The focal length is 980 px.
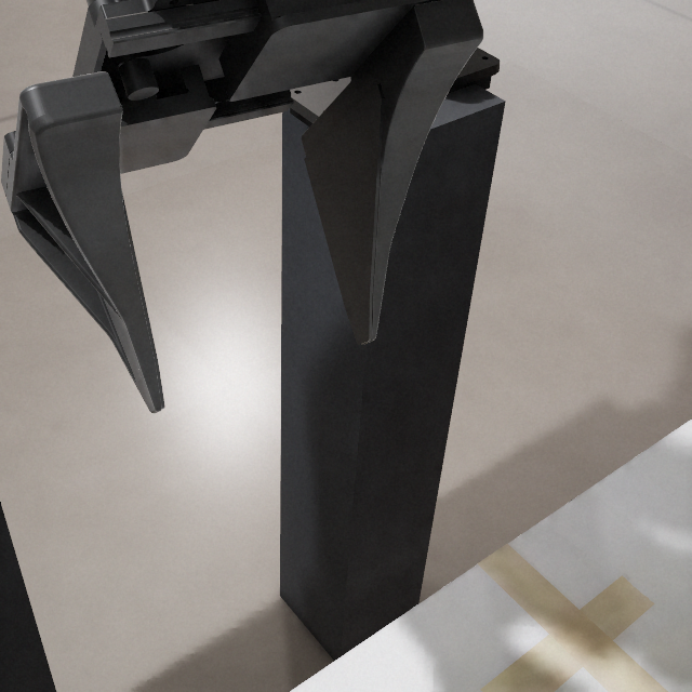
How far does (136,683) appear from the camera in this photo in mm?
1298

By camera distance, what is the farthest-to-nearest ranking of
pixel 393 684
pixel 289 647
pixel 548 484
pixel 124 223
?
pixel 548 484, pixel 289 647, pixel 393 684, pixel 124 223

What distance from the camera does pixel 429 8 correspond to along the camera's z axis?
261 mm

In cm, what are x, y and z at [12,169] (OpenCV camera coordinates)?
(-9.4, -5.0, 27.4)

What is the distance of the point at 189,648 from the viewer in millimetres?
1341

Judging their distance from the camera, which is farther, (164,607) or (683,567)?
(164,607)

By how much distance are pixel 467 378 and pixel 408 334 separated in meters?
0.813

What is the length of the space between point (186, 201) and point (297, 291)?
1.205 meters

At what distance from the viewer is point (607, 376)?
70.36 inches

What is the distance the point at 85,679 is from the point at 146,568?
0.186 m

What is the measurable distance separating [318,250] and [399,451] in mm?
275

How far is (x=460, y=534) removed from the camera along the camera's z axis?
150.6 cm

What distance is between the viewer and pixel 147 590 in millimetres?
1405

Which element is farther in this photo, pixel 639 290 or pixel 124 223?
pixel 639 290

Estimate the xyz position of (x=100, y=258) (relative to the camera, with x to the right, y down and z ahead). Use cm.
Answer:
(-6.8, -2.4, 27.0)

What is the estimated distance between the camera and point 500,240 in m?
2.088

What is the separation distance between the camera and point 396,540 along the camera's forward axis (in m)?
1.217

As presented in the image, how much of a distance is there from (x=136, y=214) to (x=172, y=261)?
18.5cm

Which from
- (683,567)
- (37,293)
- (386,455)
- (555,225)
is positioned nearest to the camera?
(683,567)

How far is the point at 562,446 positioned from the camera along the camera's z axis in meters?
1.654

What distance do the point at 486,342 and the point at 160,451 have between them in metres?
0.641

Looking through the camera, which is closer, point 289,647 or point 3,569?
point 3,569

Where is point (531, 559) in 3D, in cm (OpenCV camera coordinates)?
(10.5, 12.1, 55.4)
